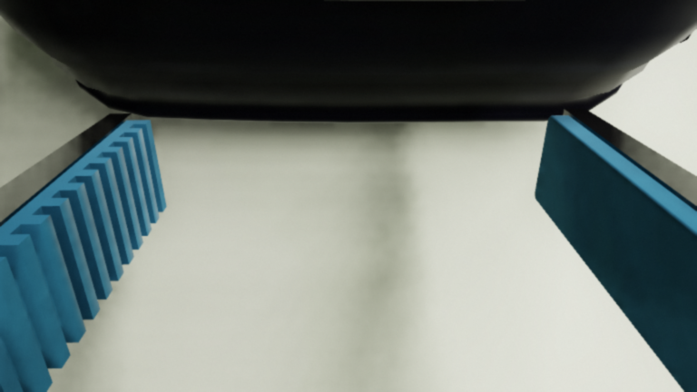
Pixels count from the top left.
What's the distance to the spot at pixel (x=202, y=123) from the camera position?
5.5 inches
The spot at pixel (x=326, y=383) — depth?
4.8 inches
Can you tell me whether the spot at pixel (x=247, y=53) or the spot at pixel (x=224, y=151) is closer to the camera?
The spot at pixel (x=247, y=53)
